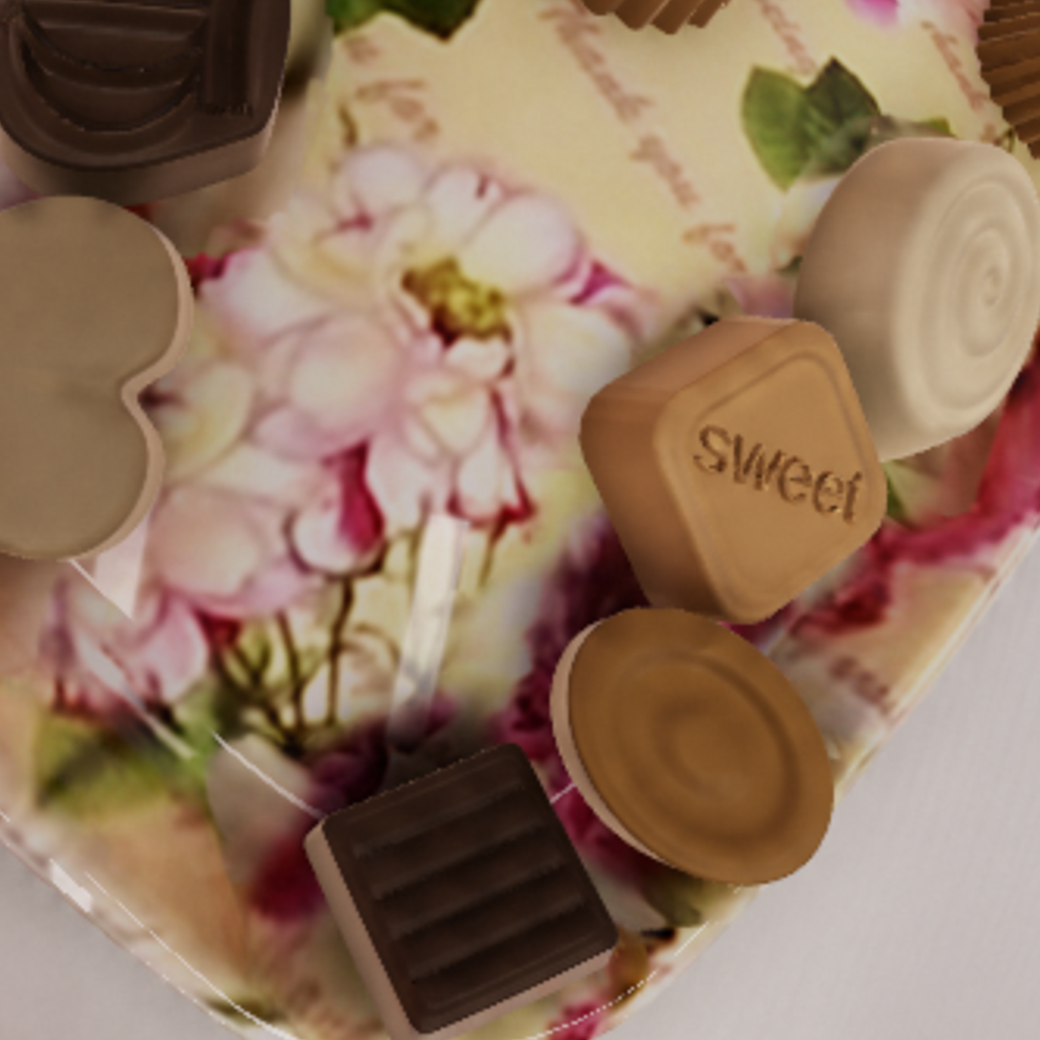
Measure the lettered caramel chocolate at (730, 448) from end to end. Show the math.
Real size ≈ 2.7 cm
Endpoints: (682, 340), (797, 596)
Size in pixels = √((797 − 682)² + (596 − 340)²) = 281 px
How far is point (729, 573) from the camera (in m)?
0.083
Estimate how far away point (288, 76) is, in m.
0.083
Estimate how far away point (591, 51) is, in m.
0.093
